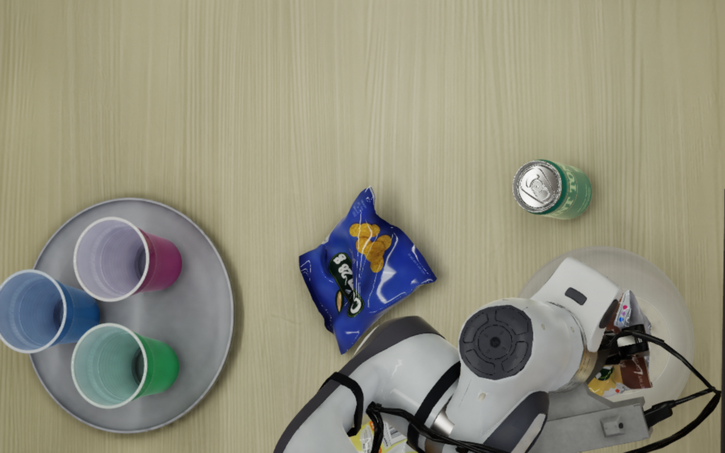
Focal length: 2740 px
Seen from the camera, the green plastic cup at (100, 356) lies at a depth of 9.9 feet.
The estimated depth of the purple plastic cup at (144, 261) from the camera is 10.1 feet.
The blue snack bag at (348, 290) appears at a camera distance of 9.7 feet.
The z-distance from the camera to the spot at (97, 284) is 9.9 feet.
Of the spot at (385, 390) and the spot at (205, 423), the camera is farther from the spot at (205, 423).
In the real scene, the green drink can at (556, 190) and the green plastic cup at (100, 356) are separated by 1.8 feet, point to point.
